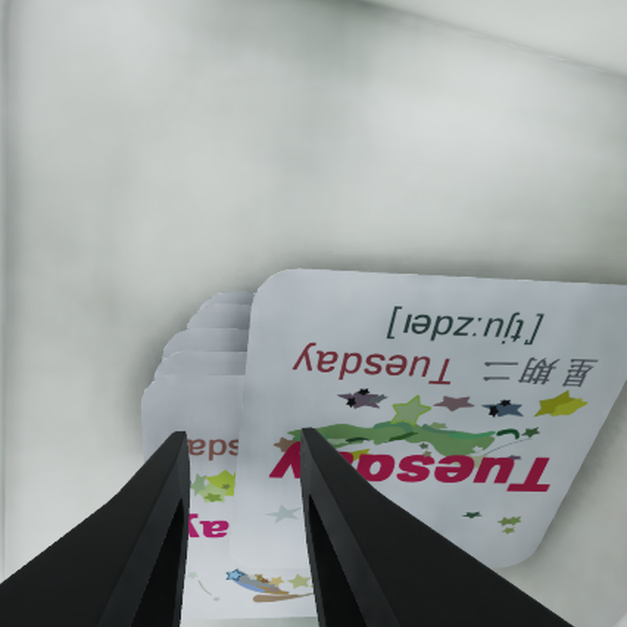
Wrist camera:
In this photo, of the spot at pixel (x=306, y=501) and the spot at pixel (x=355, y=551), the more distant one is the spot at pixel (x=306, y=501).
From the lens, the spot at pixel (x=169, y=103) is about 103mm away.
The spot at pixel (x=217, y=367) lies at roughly 123mm from the camera.
